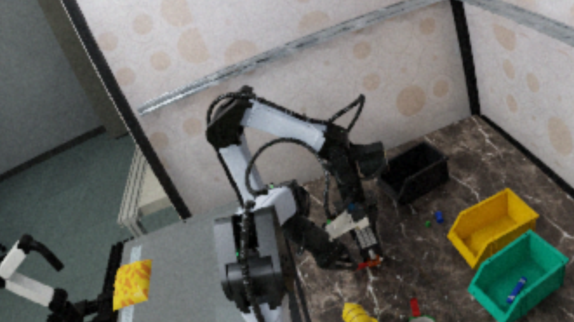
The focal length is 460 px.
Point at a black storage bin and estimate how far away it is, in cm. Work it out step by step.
Position in the image: (414, 161)
Opposite edges: (384, 189), (446, 154)
Apparent size = √((446 - 384)² + (189 - 154)²) = 71 px
True size ≈ 19.2 cm
Distance from the camera = focal length × true size / apparent size = 460 × 19.2 / 71 = 124.4 cm
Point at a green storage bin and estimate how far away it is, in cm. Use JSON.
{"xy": [498, 288], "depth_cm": 85.4}
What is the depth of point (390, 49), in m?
1.33
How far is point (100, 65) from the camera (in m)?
1.18
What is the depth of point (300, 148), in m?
1.44
